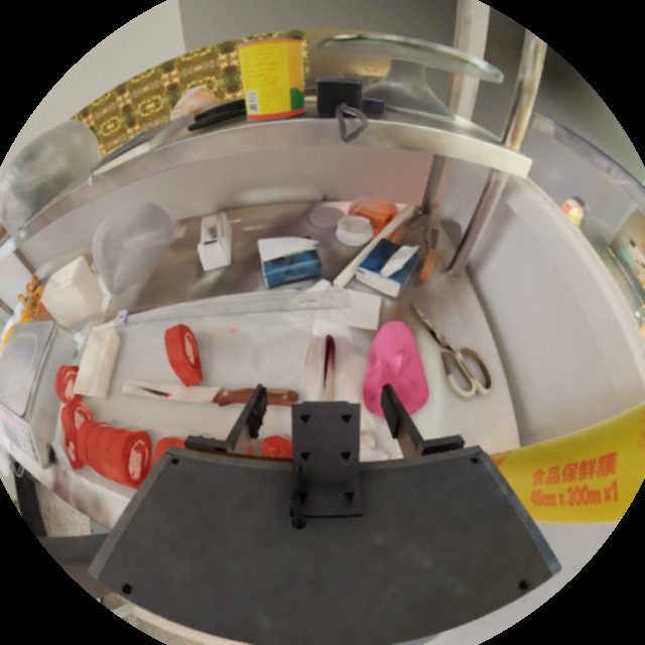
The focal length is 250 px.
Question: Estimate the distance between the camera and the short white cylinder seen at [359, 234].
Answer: Roughly 49.7 centimeters.

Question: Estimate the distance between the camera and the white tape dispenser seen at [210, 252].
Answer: Roughly 46.3 centimeters.

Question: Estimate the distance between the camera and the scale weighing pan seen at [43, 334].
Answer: Roughly 28.9 centimeters.

